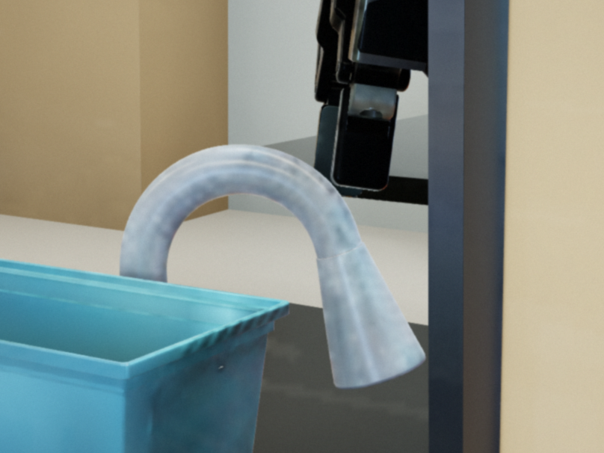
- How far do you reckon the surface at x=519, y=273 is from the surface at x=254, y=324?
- 102 millimeters
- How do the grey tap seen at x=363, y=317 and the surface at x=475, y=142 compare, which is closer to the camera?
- the surface at x=475, y=142
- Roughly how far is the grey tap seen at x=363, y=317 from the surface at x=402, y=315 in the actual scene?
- 20 millimeters
